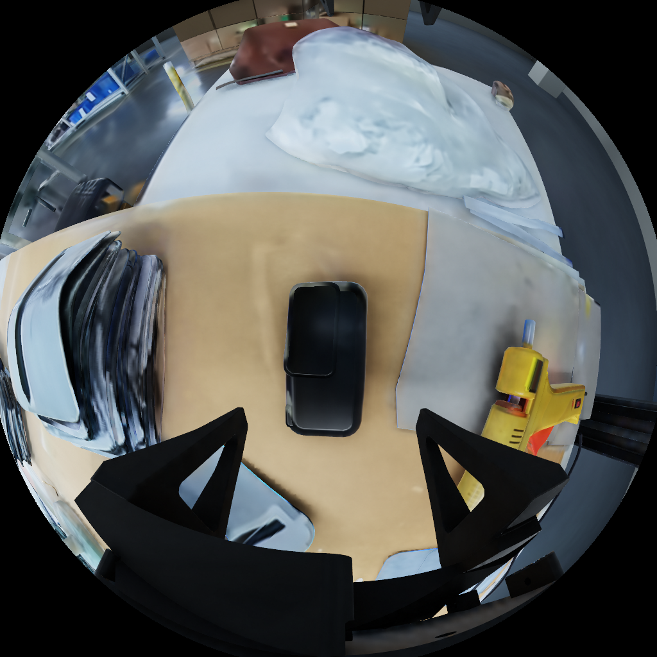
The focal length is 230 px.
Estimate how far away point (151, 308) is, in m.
0.167
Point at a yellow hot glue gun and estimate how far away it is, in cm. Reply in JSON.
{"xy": [521, 407], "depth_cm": 13.7}
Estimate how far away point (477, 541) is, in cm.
4.2
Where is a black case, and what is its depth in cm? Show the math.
Position in the image: (330, 326)
Edge pixels: (321, 436), (327, 281)
Apparent size = √((327 - 321)² + (436 - 281)²) = 155 px
Actual size ≈ 10.6 cm
Distance from the camera = focal length × actual size / apparent size = 230 × 10.6 / 155 = 15.7 cm
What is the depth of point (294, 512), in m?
0.159
